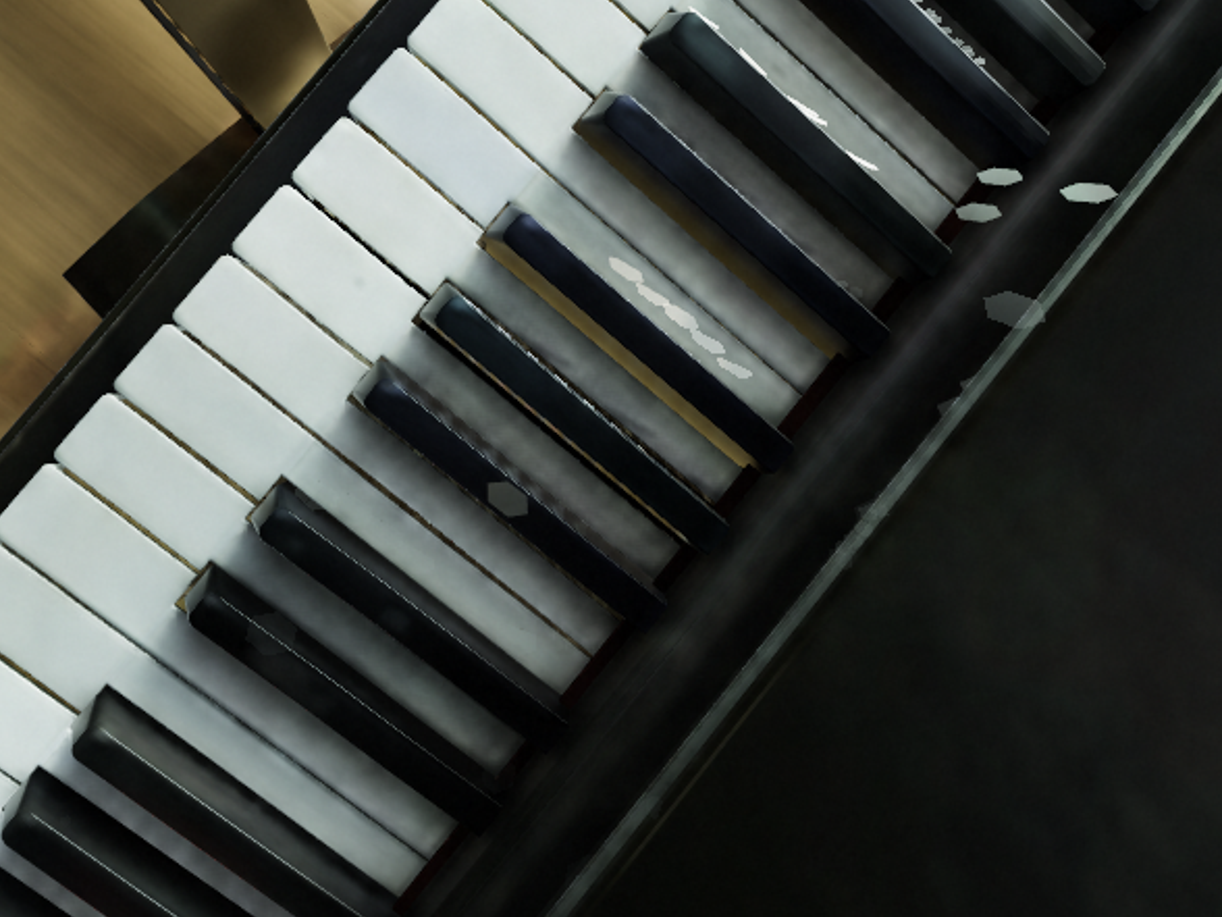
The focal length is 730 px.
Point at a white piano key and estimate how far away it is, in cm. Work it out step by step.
Location: (312, 250)
Edges: (256, 214), (671, 557)
Size in pixels = sqrt((671 - 256)**2 + (557 - 214)**2) = 538 px
Real size ~ 14.6 cm
Distance = focal length * real size / size in pixels = 730 * 14.6 / 538 = 19.8 cm
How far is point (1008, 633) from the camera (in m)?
0.117
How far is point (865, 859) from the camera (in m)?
0.113
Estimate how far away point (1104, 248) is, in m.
0.137
